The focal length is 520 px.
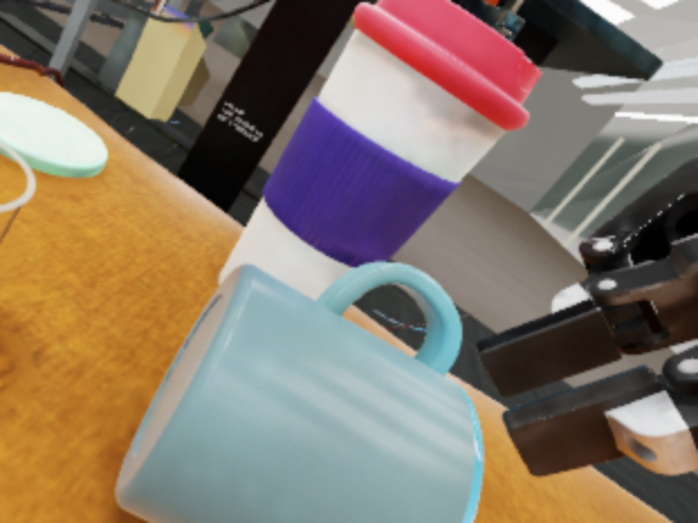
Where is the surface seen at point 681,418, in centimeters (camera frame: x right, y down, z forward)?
(7.6, 3.7, 14.5)

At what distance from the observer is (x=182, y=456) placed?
0.406 feet

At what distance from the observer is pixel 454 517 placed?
0.479 ft

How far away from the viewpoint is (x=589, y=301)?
18.2 centimetres

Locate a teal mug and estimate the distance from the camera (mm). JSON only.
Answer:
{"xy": [304, 420], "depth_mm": 134}

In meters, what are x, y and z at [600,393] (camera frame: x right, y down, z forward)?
(0.063, 0.034, 0.155)

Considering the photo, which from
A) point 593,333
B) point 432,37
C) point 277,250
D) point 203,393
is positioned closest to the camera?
point 203,393

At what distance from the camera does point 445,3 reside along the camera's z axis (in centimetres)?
22.0

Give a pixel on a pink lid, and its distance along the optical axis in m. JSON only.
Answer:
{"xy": [485, 79], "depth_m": 0.228}

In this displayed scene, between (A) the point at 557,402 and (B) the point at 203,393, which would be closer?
(B) the point at 203,393

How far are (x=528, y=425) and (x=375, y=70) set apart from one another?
15.1cm

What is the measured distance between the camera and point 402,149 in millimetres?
237

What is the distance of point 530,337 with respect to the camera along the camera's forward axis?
0.183 metres

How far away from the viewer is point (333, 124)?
0.242 metres

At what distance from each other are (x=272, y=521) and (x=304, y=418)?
0.087ft

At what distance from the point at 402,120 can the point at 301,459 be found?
152 millimetres

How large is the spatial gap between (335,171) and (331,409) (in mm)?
132

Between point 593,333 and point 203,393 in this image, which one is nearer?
point 203,393

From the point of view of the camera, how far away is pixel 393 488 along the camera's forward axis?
0.461 feet
